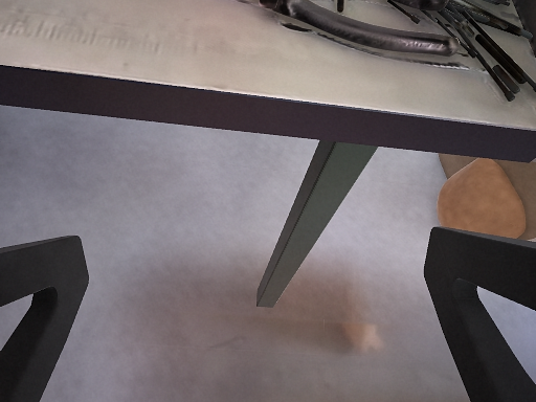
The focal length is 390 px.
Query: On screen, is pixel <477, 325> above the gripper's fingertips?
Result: No.
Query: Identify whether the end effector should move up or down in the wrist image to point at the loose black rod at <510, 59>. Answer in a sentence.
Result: Judging by the wrist camera, the tool tip reaches alignment with the loose black rod at <510, 59> by moving up.
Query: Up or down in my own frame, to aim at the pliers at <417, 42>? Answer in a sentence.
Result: In my own camera frame, to point at the pliers I have to go up.
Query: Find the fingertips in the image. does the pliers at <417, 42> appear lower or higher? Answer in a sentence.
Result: In the image, the pliers at <417, 42> appears higher than the fingertips.
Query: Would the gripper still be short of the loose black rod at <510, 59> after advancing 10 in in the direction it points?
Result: No
